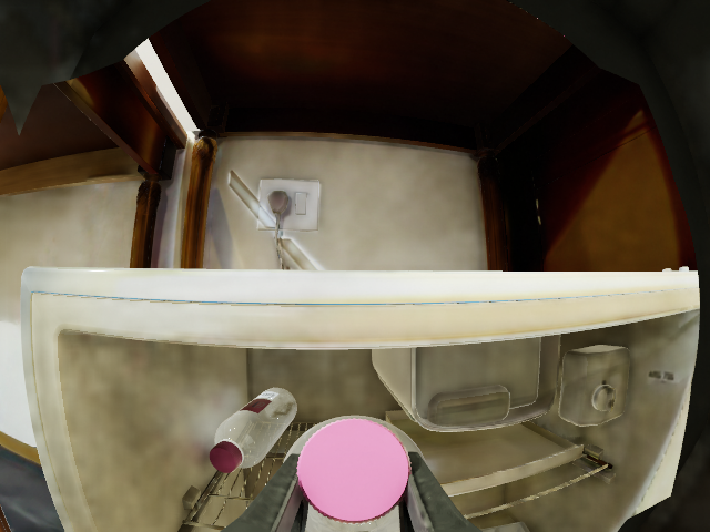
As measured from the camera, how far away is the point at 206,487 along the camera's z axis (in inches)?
9.44

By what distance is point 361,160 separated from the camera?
24.29 inches

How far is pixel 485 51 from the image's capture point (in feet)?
1.286

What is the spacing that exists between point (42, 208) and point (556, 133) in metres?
1.115

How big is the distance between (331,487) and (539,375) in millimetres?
311

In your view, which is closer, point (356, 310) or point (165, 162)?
point (356, 310)

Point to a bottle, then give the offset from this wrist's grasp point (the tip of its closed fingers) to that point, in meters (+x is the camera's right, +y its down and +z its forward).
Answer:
(279, 410), offset (-0.095, 0.120, 0.280)

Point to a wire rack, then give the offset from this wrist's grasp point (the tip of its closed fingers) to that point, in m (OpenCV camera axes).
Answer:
[215,479], offset (-0.141, 0.155, 0.167)

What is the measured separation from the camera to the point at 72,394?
10.1 cm

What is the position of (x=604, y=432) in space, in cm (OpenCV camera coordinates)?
(26.6, 17.8, 23.5)

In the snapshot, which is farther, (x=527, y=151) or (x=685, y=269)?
(x=527, y=151)

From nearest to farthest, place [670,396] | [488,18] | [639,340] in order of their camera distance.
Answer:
[670,396] → [639,340] → [488,18]

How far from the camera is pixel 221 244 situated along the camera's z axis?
55.8cm

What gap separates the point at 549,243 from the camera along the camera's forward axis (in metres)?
0.508

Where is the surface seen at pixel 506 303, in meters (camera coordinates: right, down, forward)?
(0.061, 0.015, 0.118)

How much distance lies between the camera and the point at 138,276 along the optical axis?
104 millimetres

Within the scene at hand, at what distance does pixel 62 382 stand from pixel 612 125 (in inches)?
24.57

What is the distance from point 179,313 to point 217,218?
508mm

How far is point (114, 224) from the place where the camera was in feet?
1.727
